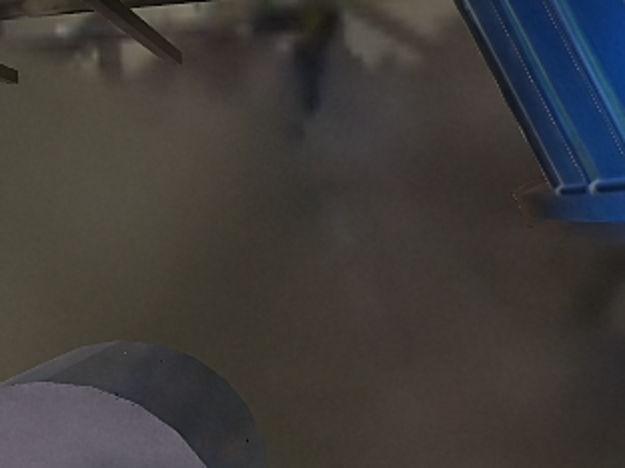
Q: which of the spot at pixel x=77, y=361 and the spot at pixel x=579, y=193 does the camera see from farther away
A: spot at pixel x=77, y=361
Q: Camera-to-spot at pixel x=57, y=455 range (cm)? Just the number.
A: 74.6
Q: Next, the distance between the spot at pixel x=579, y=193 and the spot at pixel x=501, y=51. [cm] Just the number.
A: 23.4
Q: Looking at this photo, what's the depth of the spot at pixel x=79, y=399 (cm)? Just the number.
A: 74.0
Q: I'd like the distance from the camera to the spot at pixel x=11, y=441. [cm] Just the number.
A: 75.3
